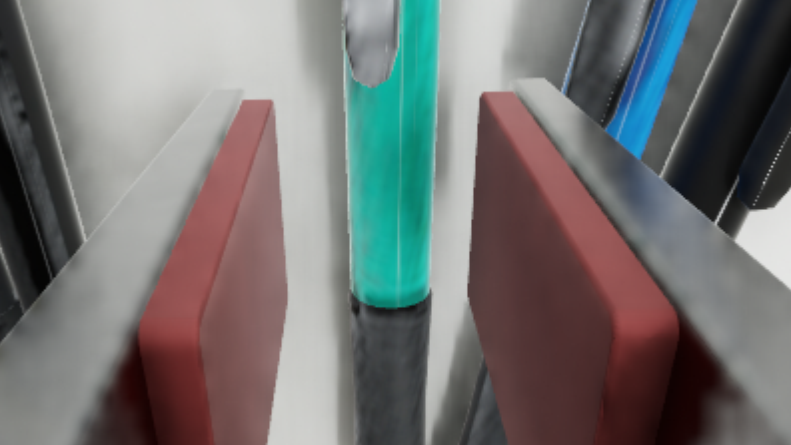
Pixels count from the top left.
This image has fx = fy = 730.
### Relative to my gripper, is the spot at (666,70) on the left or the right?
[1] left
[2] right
2

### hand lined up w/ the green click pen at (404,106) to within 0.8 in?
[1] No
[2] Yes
2

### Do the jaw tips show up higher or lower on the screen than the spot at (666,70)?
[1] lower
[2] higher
1

